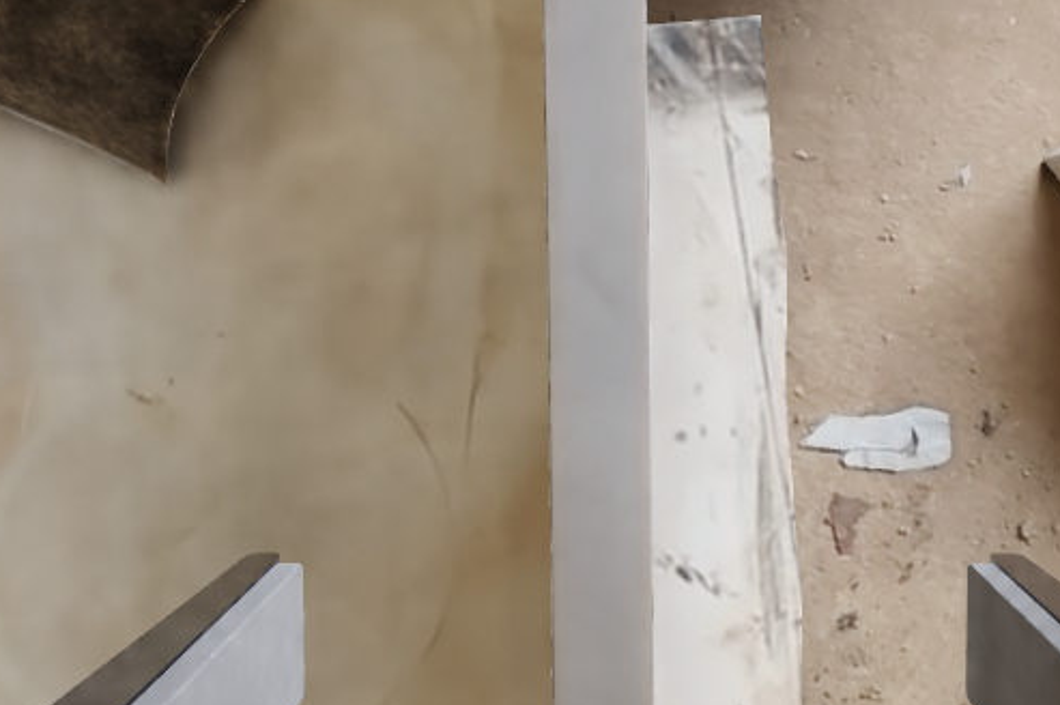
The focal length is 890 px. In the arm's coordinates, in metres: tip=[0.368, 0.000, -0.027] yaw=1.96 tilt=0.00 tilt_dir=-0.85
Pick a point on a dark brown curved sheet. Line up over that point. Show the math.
Dark brown curved sheet: at (74, 50)
Going straight down, the gripper lands at: (632, 518)
Error right in the image ≈ -0.215 m
Error up in the image ≈ 0.118 m
Image right, in the arm's axes = (cos(yaw), sin(yaw)) = (cos(1.96), sin(1.96)) = (-0.379, 0.925)
Image up, in the arm's axes = (-sin(yaw), cos(yaw)) = (-0.925, -0.379)
Move = error right · image right + error up · image up = -0.215 · (-0.379, 0.925) + 0.118 · (-0.925, -0.379) = (-0.028, -0.244) m
Goal = tip + move = (0.368, 0.000) + (-0.028, -0.244) = (0.340, -0.244) m
Length of the move = √((-0.028)² + (-0.244)²) = 0.246 m
Lined up already (within 0.02 m)? 0.246 ≥ 0.02, so no
